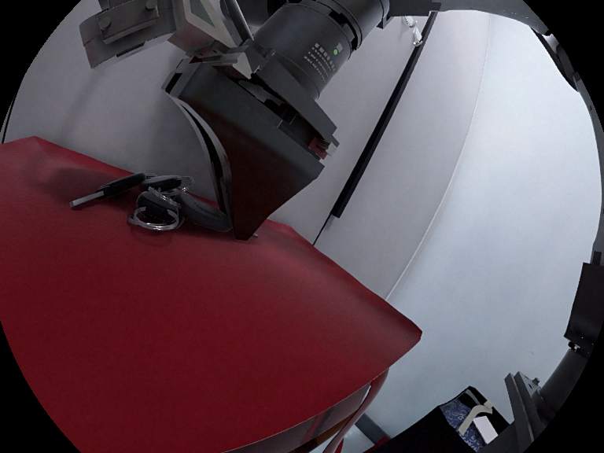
Q1. Find the distance between the small black key at pixel (148, 206) and the camera.
a. 46 millimetres
b. 94 millimetres
A1. b

Q2. Is point (197, 213) less than 50 millimetres away from where the picture was taken?
a. No
b. Yes
A2. a

Q3. Say the depth of point (289, 149).
a. 37 millimetres
b. 111 millimetres
c. 191 millimetres
d. 64 millimetres
A3. b

Q4. Give me the depth of the round black key at pixel (172, 181).
a. 123 millimetres
b. 83 millimetres
c. 183 millimetres
A4. a

Q5. What's the distance from my viewpoint to the large dark grey key at pixel (183, 200)?
a. 117 millimetres
b. 79 millimetres
A5. a

Q6. Answer this for the image: point (363, 211) closer to the camera than point (129, 208)?
a. No
b. Yes
A6. a

Q7. Along the viewing direction, how far away is the long black key at pixel (102, 193)?
a. 84 millimetres
b. 55 millimetres
A7. a

